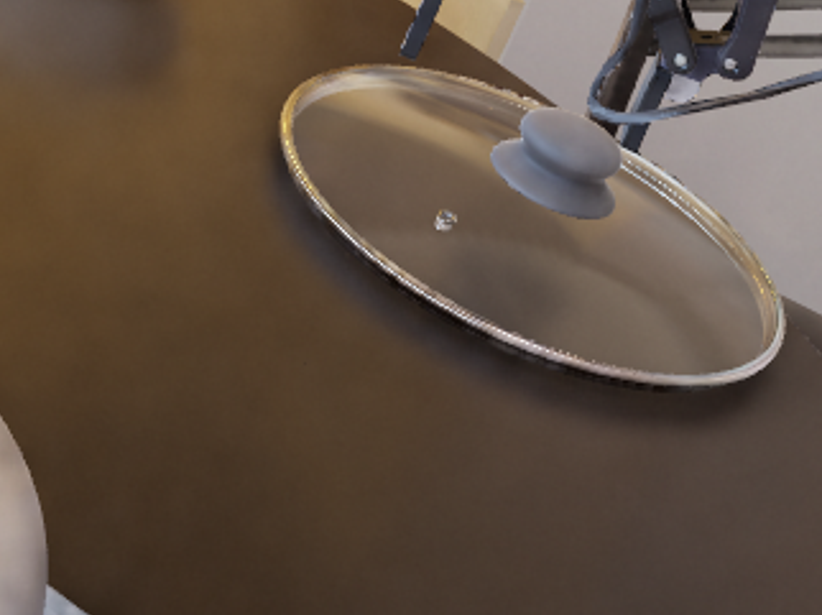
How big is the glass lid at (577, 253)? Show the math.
True span ≈ 26.5 cm
Edges: (291, 97), (772, 359)
Span in pixels = sqrt((772 - 291)^2 + (359 - 97)^2) = 548 px
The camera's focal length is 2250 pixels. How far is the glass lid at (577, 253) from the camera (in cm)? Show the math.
Distance from the camera = focal length * true span / span in pixels = 2250 * 26.5 / 548 = 108.8 cm
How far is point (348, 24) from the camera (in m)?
1.27
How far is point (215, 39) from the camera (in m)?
1.19
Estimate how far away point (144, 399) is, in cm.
87.5
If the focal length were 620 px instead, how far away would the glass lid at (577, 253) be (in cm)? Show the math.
Distance from the camera = focal length * true span / span in pixels = 620 * 26.5 / 548 = 30.0 cm
